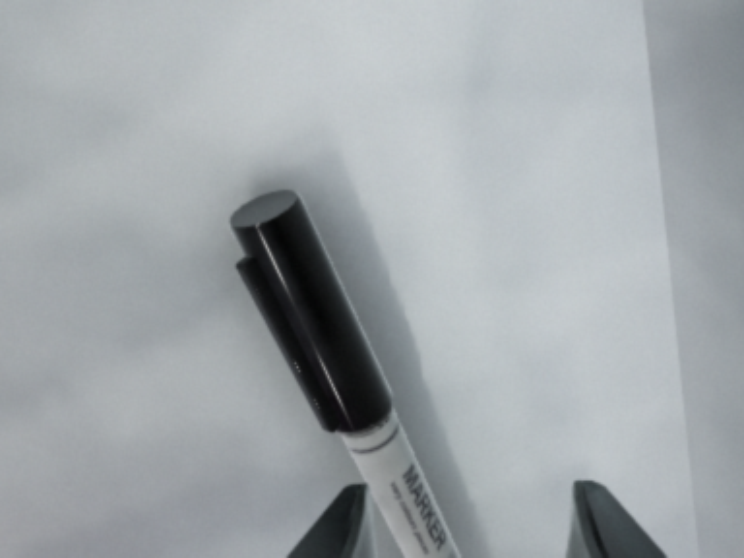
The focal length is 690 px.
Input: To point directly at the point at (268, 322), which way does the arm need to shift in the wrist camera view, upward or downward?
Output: up
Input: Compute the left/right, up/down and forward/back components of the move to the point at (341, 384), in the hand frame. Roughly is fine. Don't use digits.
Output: left: two centimetres, up: zero centimetres, forward: three centimetres
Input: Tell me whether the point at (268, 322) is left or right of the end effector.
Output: left
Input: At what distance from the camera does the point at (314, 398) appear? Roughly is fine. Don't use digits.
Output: twelve centimetres
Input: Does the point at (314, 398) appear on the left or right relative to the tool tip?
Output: left
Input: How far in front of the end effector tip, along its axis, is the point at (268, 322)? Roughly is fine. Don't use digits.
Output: three centimetres
